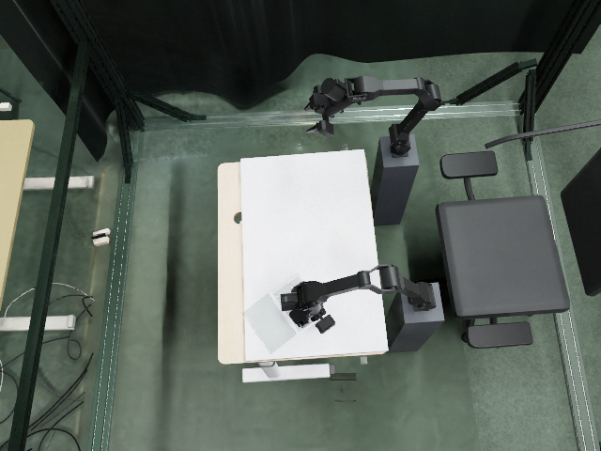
Measured from the camera, pixel <211, 349> is 2.6 meters away.
The Euclidean distance from pixel <547, 131> to pixel <211, 349> measures 1.8 meters.
Looking at pixel <53, 425> and pixel <545, 142>, what sits nearer the lens is pixel <53, 425>.
The 3D distance between pixel <413, 250> and pixel <53, 425> comes to 1.8 meters.
From pixel <545, 142> to pixel <193, 427> it is 2.2 meters.
In camera coordinates, pixel <547, 131> has a depth of 1.4 meters.
Pixel <413, 250> sits 2.8 meters from the camera.
From the viewpoint of this photo, pixel <193, 427> is 2.5 meters away.
